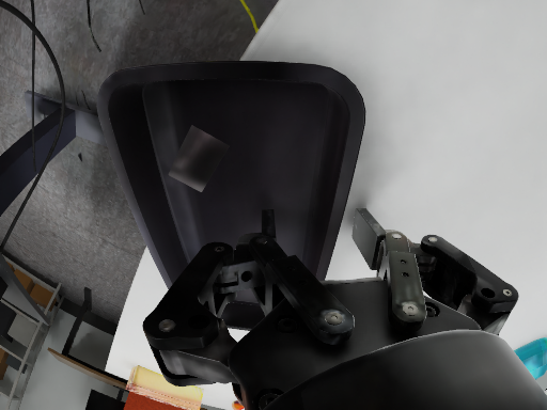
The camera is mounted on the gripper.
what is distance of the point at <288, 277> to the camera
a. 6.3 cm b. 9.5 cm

b. 9.5 cm

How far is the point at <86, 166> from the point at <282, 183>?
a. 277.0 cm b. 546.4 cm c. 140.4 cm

c. 140.4 cm

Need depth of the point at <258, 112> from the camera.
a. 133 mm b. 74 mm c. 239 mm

a. 133 mm

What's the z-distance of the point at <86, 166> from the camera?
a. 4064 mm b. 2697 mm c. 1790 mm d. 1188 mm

d. 1188 mm

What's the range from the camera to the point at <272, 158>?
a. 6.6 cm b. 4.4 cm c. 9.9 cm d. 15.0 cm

d. 15.0 cm

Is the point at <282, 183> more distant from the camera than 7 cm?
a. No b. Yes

b. Yes

